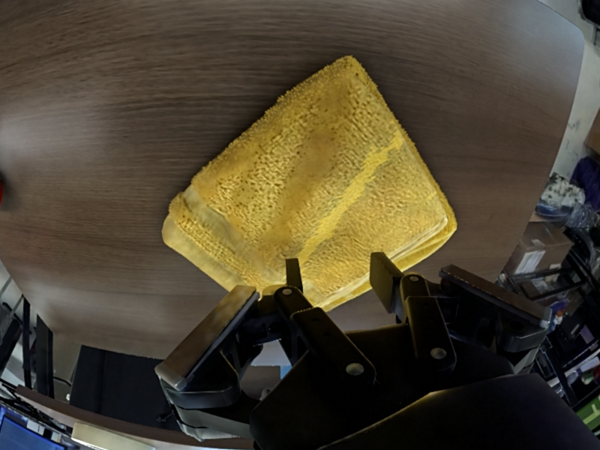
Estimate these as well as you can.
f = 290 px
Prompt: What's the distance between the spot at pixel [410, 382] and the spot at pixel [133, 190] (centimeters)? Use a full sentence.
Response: Measured in 3D, the distance from the spot at pixel [410, 382] to the spot at pixel [133, 190] is 20.7 centimetres.

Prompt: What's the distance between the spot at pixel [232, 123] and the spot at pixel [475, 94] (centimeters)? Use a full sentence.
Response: Measured in 3D, the distance from the spot at pixel [232, 123] to the spot at pixel [475, 94] is 17.1 centimetres.

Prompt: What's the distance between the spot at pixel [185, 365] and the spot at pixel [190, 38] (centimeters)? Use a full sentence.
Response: Measured in 3D, the distance from the spot at pixel [185, 365] to the spot at pixel [190, 38] is 16.2 centimetres.

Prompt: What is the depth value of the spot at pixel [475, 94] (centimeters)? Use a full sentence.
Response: The photo places the spot at pixel [475, 94] at a depth of 16.6 centimetres.

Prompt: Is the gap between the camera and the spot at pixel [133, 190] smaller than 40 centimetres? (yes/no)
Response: yes

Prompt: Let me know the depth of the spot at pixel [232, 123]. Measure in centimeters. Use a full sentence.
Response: From the lens, the spot at pixel [232, 123] is about 16.8 centimetres away.

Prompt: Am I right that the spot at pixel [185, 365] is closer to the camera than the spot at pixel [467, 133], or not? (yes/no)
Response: yes

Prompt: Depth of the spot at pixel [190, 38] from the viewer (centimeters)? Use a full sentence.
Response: In camera coordinates, the spot at pixel [190, 38] has a depth of 13.3 centimetres.

